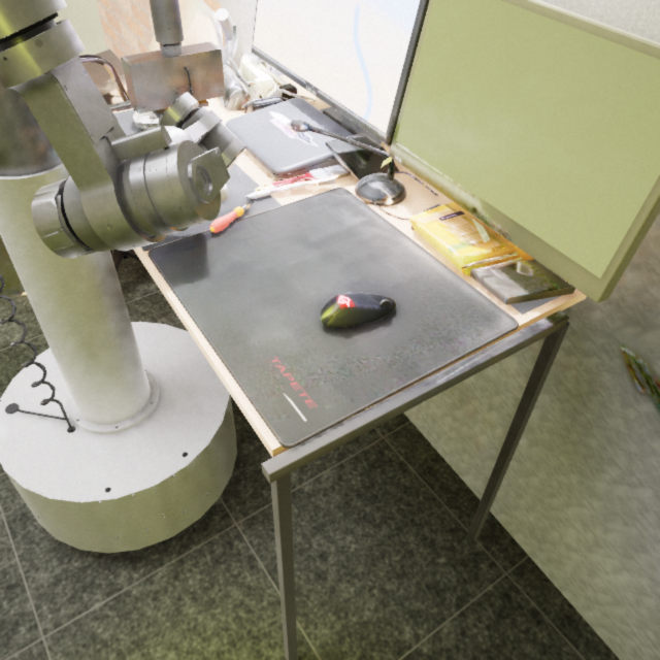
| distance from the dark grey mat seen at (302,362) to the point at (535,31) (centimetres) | 53.8 |
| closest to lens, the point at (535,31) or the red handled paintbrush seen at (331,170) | point at (535,31) |
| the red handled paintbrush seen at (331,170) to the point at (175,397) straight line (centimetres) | 61.0 |
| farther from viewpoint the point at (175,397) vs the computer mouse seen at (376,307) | point at (175,397) |
